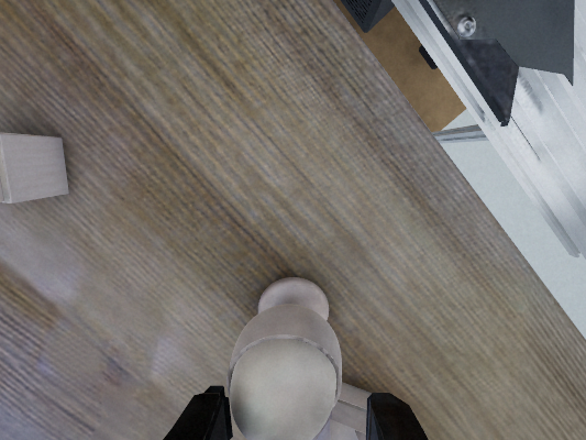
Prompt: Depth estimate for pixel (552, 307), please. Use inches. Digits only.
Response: 6.3

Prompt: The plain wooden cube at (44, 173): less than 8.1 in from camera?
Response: Yep.

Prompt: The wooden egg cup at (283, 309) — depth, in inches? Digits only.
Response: 4.9

